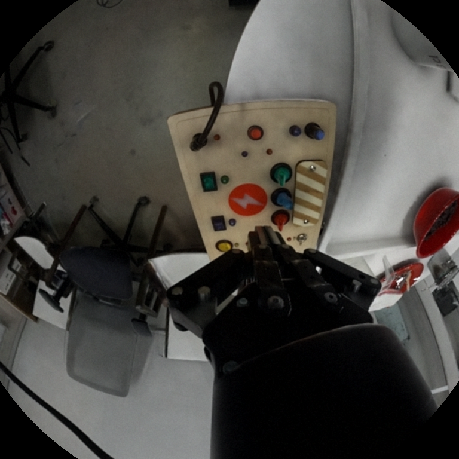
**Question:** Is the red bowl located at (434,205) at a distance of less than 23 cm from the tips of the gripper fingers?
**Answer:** no

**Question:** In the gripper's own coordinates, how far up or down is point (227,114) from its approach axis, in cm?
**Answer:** 10.6 cm up

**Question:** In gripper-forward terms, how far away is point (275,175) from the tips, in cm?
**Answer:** 2.1 cm

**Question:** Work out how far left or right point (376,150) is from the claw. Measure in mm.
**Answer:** 148 mm to the right

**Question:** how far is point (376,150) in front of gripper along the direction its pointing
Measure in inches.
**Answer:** 1.4 in

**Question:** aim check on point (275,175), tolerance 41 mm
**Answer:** no

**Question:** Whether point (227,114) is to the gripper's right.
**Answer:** no

